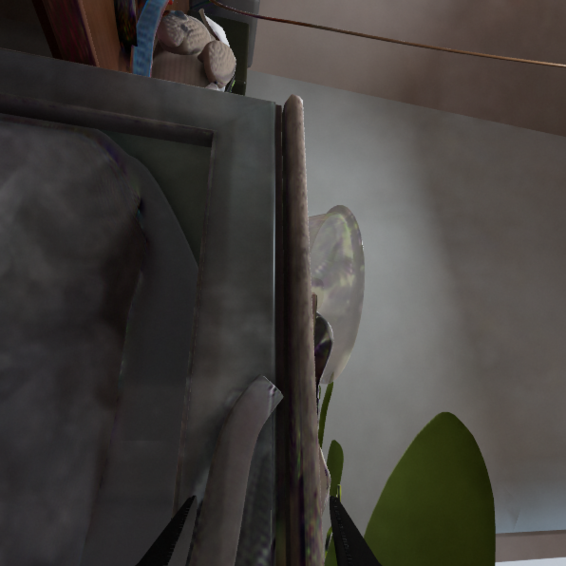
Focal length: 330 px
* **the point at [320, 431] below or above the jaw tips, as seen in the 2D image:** Above
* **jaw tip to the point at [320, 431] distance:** 323 mm
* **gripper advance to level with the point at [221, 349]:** 91 mm
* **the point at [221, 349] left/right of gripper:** Left
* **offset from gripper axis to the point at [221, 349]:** Left by 28 mm, up by 20 mm
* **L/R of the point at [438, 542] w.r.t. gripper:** Right
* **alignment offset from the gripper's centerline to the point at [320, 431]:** Right by 60 mm, down by 160 mm
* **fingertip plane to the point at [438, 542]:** 79 mm
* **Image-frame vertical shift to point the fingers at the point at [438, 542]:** Down
